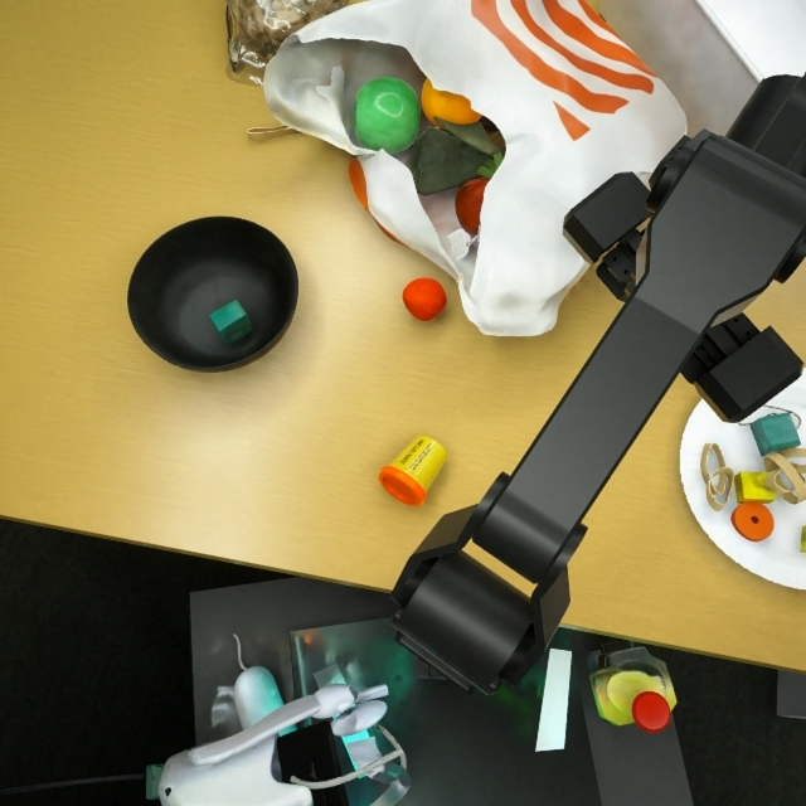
How wide is the green block at pixel (232, 317) from the gripper's point of view (cm)? Tell me briefly.
About 3.5 centimeters, judging by the image.
In terms of distance to the camera, which is greater: the headset at pixel (316, 770) or the green round toy fruit at pixel (375, 103)? Answer in a sentence.
The green round toy fruit is further away.
